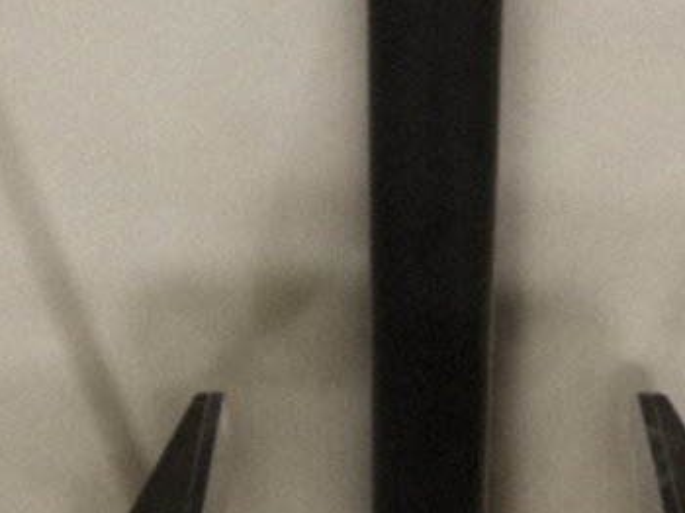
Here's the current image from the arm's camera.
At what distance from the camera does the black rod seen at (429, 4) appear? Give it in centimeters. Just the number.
11.7
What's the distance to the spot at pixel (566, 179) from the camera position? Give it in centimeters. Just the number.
13.5
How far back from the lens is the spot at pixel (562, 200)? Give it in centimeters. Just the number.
13.6
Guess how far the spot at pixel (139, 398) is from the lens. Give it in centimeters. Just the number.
14.8
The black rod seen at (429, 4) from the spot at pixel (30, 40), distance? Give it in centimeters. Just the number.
3.4
